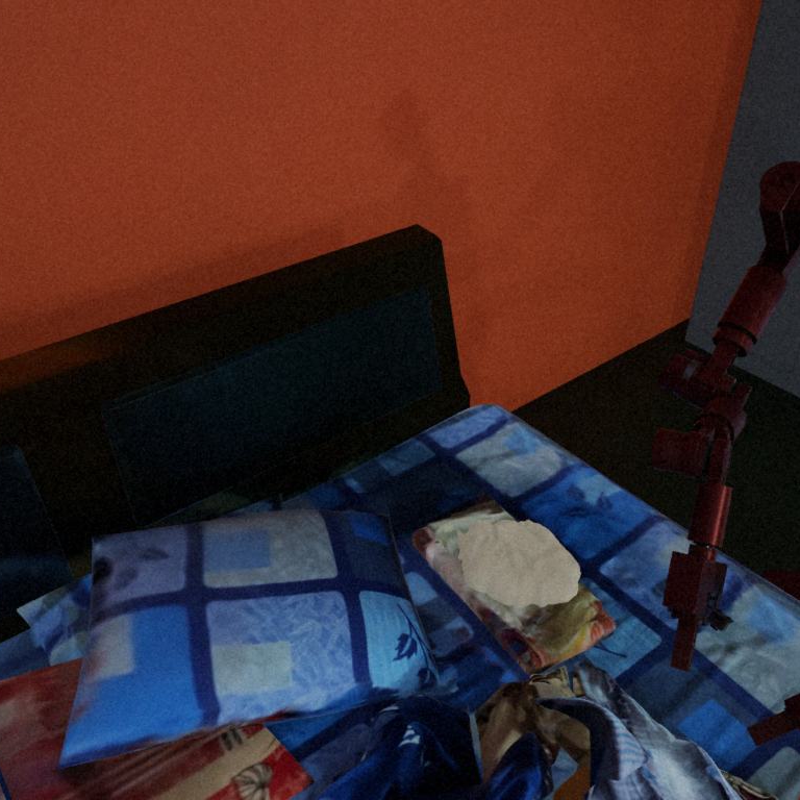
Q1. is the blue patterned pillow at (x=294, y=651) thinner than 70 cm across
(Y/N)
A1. Y.

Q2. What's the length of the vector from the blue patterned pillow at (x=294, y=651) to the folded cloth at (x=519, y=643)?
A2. ~36 cm

